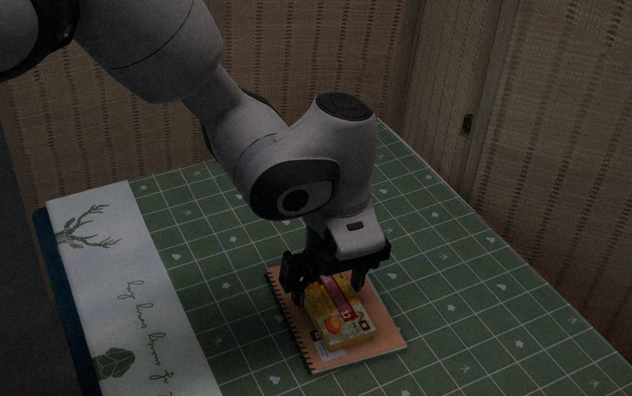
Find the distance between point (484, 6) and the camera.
110 centimeters
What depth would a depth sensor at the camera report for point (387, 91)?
167 centimeters
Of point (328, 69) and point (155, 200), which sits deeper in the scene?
point (328, 69)
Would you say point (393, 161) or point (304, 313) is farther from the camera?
point (393, 161)
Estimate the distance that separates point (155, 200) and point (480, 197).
59 centimeters
